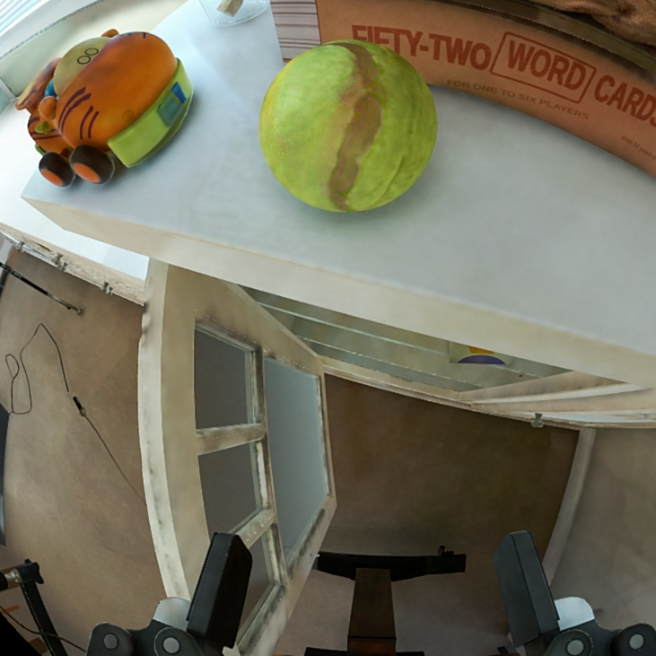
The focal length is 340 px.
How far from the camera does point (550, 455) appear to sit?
3.326 ft

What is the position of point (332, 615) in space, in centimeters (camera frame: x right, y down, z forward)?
(-3.2, 112.8, 100.0)

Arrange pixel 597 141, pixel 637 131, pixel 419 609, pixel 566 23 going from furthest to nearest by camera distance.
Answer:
pixel 419 609 > pixel 597 141 > pixel 637 131 > pixel 566 23

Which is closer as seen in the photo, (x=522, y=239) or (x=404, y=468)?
(x=522, y=239)

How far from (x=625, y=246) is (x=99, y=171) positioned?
0.892 feet

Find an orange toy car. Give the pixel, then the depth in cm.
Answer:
(144, 89), 12.7 cm

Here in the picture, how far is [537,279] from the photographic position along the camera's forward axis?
0.375 ft

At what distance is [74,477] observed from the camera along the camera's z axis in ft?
4.15

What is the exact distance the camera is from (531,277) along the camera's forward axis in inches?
4.53

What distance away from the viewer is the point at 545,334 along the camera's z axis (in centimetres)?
11.8

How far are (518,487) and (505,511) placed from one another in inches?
4.06

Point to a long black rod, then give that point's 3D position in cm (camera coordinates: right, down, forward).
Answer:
(7, 269), at (-135.3, -18.6, 95.7)

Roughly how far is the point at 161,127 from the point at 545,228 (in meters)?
0.20

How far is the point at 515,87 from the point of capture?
120mm

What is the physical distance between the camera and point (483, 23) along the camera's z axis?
95mm

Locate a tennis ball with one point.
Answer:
(375, 125)

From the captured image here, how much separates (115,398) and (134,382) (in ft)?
0.46

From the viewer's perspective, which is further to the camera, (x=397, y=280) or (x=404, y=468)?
(x=404, y=468)

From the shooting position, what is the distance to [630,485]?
0.64 meters

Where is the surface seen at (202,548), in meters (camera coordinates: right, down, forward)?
(-0.117, 0.196, 0.245)
